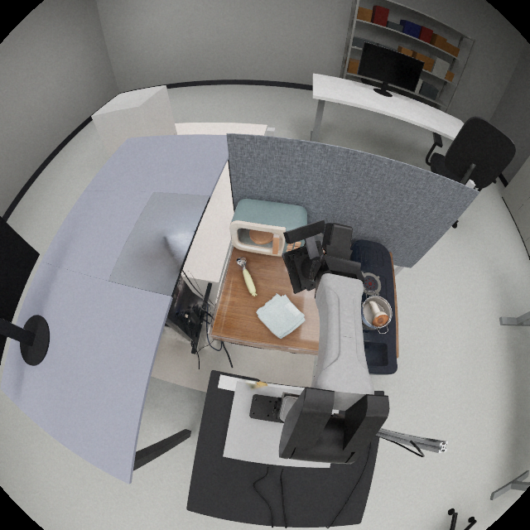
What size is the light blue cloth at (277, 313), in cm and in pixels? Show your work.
Actual size ≈ 11.8 cm
Edges: (267, 301), (293, 330)
Size in the image = sqrt((293 - 267)^2 + (330 - 301)^2) = 39 px
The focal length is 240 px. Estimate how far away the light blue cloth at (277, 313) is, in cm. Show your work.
Distance = focal length * actual size / size in the image = 240 * 11.8 / 39 = 72.6 cm
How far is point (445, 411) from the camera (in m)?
1.049
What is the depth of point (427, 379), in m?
1.177
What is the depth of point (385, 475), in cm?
88.8
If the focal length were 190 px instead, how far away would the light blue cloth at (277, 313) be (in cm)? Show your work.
Distance = focal length * actual size / size in the image = 190 * 11.8 / 39 = 57.5 cm
